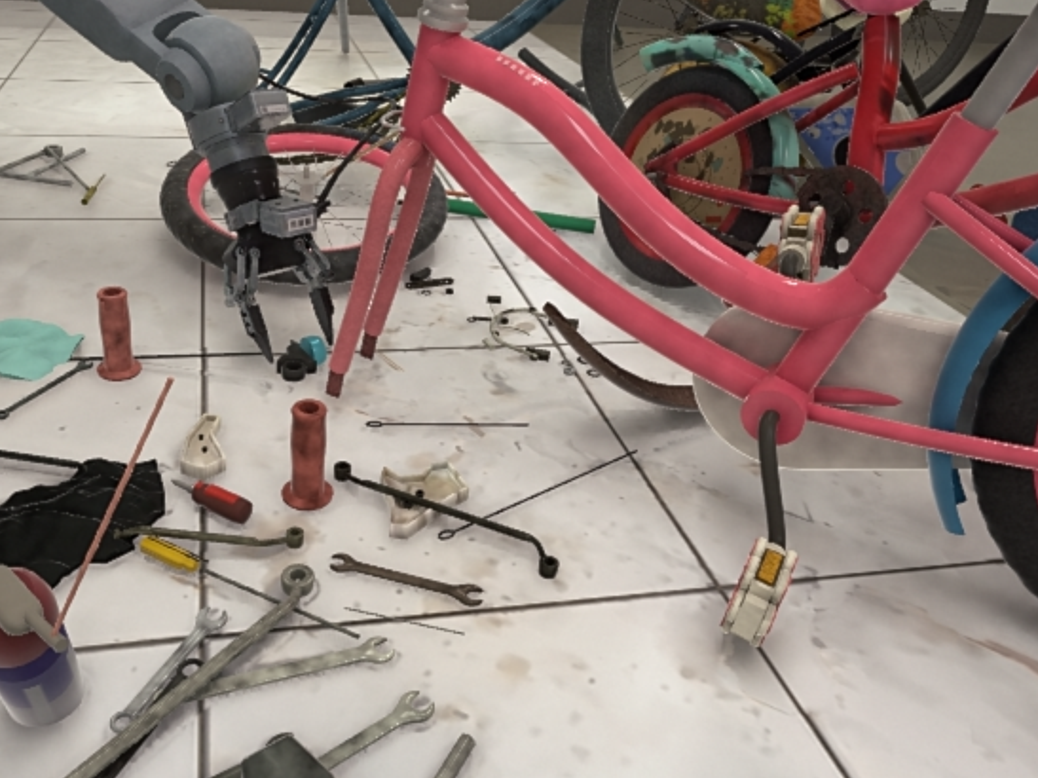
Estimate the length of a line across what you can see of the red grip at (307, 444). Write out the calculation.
Real size ≈ 9.3 cm
Endpoints: (307, 398), (307, 510)
Size in pixels = 510 - 398 = 112 px
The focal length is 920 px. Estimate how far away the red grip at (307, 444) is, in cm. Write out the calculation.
Depth = focal length × real size / size in pixels = 920 × 9.3 / 112 = 76.4 cm
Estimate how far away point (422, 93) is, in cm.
76.2
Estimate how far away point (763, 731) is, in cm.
58.9
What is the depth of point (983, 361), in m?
0.66
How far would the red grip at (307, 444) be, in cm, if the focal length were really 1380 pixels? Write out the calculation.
Depth = focal length × real size / size in pixels = 1380 × 9.3 / 112 = 114.6 cm
